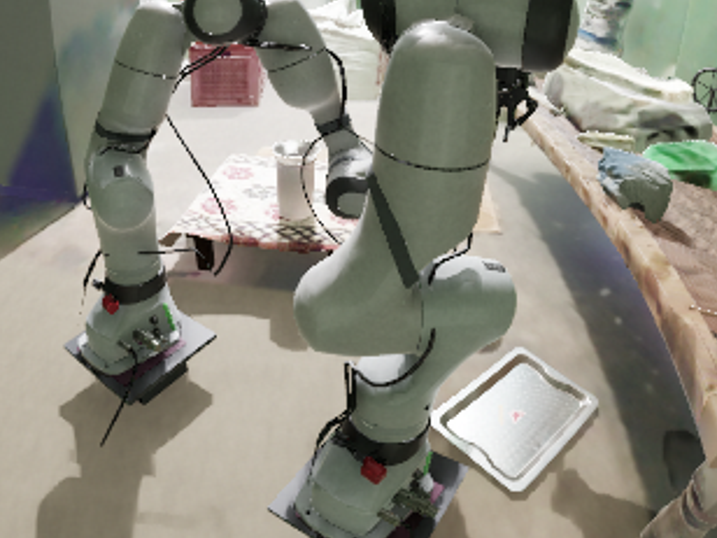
> Which one is closer up, the silver steel tray located at column 538, row 399 or the green cloth located at column 697, row 159?
the silver steel tray
> Tell me how far into the scene the spot at column 443, row 269 sits, measured from the camera. [cm]
approximately 53.8 centimeters
> Can you tell me which is farther away, the spot at column 652, row 94 or the spot at column 96, row 166?
the spot at column 652, row 94
> quick check: the spot at column 310, row 522 or the spot at column 527, row 43 closer to cam?
the spot at column 527, row 43
> Compute the depth of the spot at column 145, row 57 in camera coordinates. [cm]
approximately 65.8 centimeters
> Let me know the depth of the spot at column 301, row 315. [cm]
approximately 52.2 centimeters
> Say how far the green cloth located at column 697, row 159 is from the spot at column 96, row 166. [cm]
approximately 150.3 centimeters
